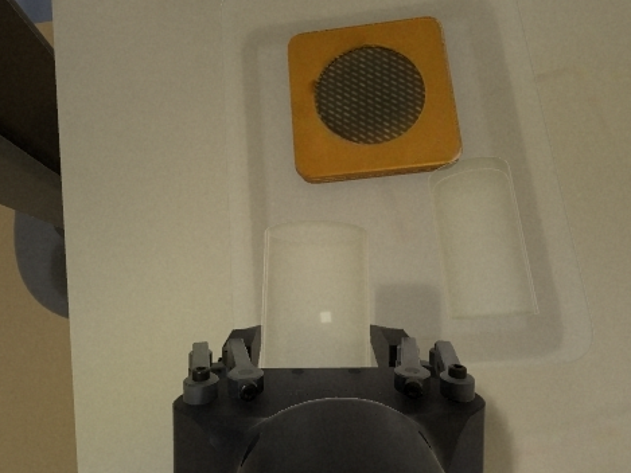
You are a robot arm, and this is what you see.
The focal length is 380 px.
Query: What's the length of the vector from the clear glass at column 474, row 281 to point column 405, row 30?
Result: 0.24 m.
Query: If you measured straight from point column 6, row 180 to the wooden coaster at column 372, row 114 with a ruler, what would you get?
Result: 0.48 m.
Query: Depth-wise, which is further back, the clear glass at column 474, row 281 or the wooden coaster at column 372, row 114?
Result: The wooden coaster.
